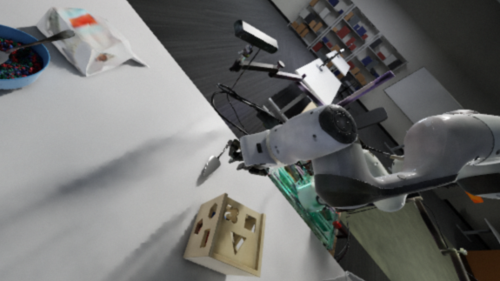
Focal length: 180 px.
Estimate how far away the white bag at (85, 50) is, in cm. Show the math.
Physical size ≈ 17.8 cm
Opposite edges: (72, 64), (111, 25)
Size in the image = √((111 − 72)² + (64 − 25)²) = 55 px
Distance from the camera = focal length × physical size / size in the image = 180 × 17.8 / 55 = 58.3 cm
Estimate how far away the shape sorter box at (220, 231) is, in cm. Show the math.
Physical size ≈ 19.1 cm
Opposite edges: (194, 223), (263, 246)
Size in the image = √((263 − 194)² + (246 − 223)²) = 73 px
Distance from the camera = focal length × physical size / size in the image = 180 × 19.1 / 73 = 47.1 cm
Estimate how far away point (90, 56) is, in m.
0.555
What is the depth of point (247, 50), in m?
0.549
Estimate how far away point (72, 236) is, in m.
0.377
